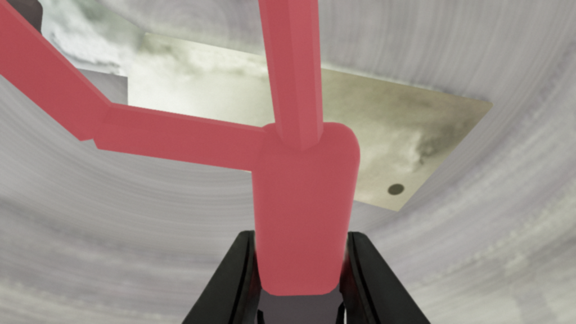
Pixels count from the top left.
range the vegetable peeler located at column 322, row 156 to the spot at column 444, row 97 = 16.2 cm
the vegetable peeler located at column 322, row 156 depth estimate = 6.0 cm
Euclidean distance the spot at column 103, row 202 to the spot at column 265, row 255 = 21.0 cm
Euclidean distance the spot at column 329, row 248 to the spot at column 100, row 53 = 15.2 cm
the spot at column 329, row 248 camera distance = 7.4 cm
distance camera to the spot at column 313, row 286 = 8.2 cm
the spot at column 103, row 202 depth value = 25.5 cm
